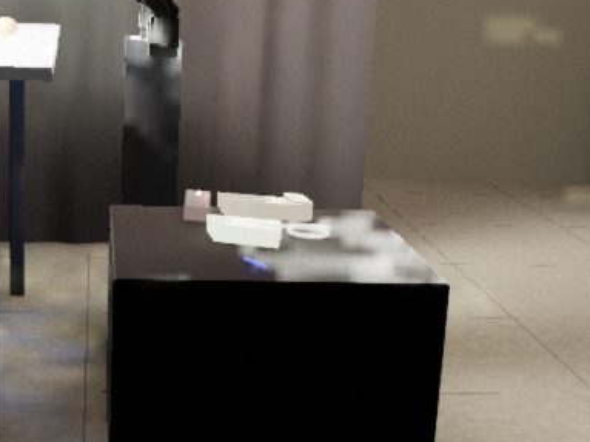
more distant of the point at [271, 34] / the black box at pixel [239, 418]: the point at [271, 34]
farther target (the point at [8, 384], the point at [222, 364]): the point at [8, 384]
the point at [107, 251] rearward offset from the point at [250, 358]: 1.80 m
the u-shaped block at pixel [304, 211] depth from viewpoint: 2.57 m
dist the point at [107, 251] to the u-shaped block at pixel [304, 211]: 1.49 m
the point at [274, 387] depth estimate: 2.12 m
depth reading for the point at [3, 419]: 2.47 m
